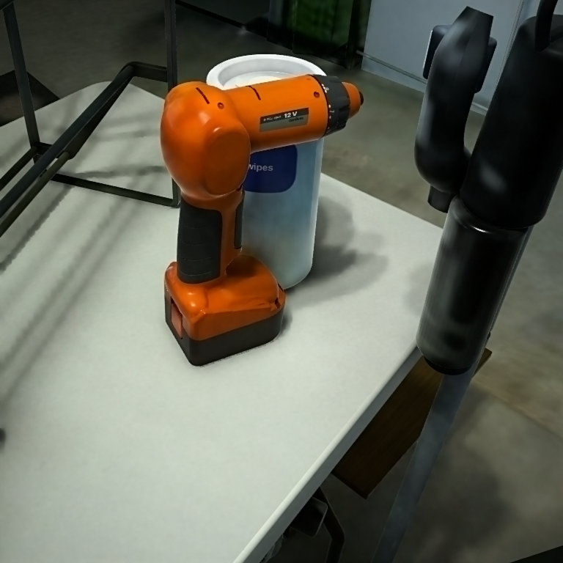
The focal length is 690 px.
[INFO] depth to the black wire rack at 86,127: 30.0 inches.
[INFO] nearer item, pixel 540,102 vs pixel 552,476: Pixel 540,102.
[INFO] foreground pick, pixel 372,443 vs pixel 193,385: Pixel 193,385.
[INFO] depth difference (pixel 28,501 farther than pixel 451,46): 2.9 inches.
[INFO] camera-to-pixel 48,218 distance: 30.6 inches.
